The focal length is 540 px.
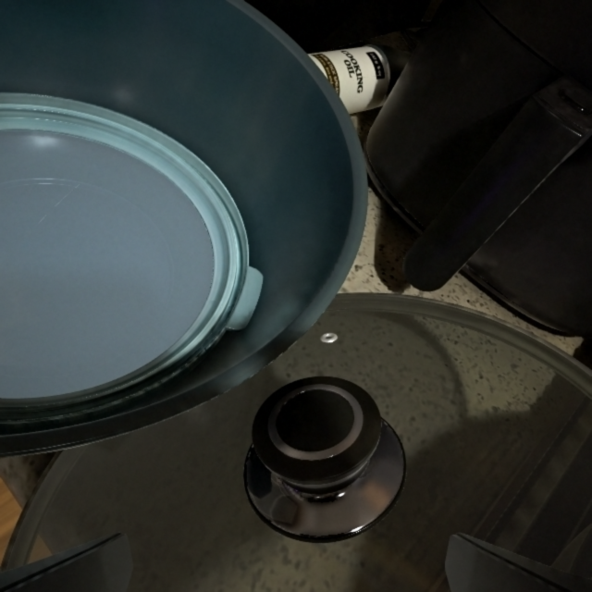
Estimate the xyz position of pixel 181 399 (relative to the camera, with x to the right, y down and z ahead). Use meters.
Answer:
(-0.036, 0.032, 0.167)

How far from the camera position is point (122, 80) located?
0.344m

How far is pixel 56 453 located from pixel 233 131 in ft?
0.686

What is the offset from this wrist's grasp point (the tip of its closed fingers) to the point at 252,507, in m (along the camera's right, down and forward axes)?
(-0.014, 0.017, 0.067)

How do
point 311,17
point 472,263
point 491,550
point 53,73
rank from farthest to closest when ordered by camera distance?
point 311,17, point 472,263, point 53,73, point 491,550

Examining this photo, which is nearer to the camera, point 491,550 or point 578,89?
point 491,550

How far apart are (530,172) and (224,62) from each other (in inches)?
7.42

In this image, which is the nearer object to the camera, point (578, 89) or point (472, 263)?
point (578, 89)

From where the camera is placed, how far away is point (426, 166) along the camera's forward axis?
1.270 feet

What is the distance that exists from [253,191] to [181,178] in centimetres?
5.0

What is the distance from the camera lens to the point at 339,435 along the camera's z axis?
0.592ft

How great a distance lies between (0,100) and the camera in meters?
0.326

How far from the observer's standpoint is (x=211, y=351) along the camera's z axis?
0.893 ft

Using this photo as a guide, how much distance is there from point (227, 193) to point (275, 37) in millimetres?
92

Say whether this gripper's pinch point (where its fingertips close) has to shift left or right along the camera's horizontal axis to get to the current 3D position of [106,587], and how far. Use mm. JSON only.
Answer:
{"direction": "left", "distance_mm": 37}

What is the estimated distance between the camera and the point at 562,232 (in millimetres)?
343

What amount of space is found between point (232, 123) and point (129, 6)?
3.55 inches

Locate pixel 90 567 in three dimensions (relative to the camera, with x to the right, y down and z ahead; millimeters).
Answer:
(-39, 51, 102)

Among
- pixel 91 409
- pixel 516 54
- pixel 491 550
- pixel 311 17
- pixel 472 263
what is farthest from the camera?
pixel 311 17

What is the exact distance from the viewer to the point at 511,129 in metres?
0.283

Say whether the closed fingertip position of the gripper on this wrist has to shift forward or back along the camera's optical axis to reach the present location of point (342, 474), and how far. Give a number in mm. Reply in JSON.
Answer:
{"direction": "forward", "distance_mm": 46}

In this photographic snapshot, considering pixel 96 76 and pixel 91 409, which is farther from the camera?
pixel 96 76

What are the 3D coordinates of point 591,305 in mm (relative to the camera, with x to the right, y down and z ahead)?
(201, 7, 365)

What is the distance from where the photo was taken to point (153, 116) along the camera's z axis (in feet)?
1.151

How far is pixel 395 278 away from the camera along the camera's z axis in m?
0.397

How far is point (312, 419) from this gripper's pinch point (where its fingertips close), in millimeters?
64

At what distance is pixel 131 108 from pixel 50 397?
20.3 centimetres
